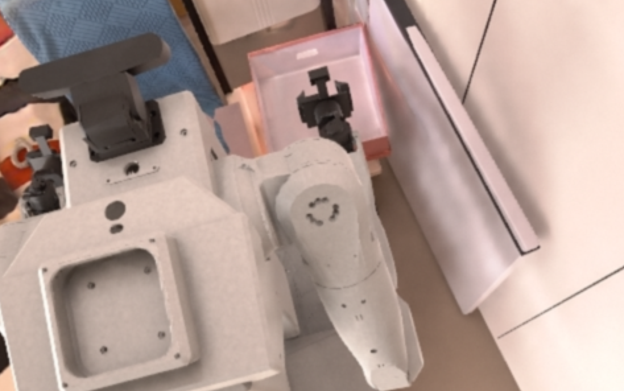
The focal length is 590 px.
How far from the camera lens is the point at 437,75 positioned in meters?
1.198

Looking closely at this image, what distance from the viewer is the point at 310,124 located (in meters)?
1.320

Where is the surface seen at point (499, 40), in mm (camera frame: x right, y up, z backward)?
(304, 253, -979)

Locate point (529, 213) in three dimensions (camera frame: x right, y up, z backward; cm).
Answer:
(41.1, -3.4, -113.9)

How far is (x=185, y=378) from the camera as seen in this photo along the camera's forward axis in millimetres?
566

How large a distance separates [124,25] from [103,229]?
2.869ft

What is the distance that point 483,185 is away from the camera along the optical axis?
1144mm

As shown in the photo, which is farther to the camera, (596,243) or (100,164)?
(596,243)

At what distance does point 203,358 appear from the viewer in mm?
569

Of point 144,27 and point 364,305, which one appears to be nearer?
point 364,305

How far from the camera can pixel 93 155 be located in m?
0.726

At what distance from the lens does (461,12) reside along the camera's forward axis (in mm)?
1077

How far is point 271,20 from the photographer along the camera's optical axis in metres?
1.470

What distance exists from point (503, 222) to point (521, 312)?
395 mm

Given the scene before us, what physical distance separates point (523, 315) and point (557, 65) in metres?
0.750

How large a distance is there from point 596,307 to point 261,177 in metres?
0.642

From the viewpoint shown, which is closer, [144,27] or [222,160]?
[222,160]

